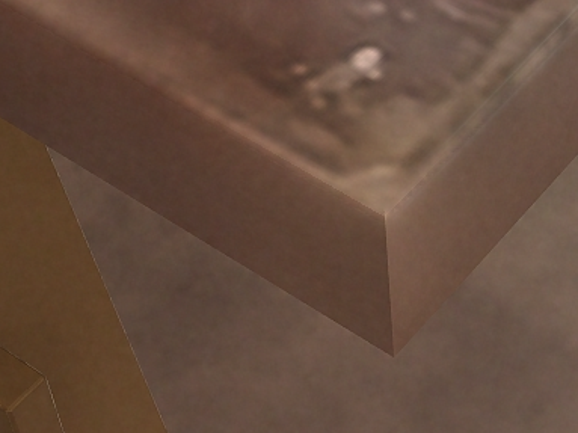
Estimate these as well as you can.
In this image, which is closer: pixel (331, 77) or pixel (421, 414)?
pixel (331, 77)
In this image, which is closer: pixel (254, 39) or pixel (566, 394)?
pixel (254, 39)
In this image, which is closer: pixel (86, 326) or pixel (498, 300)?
pixel (86, 326)
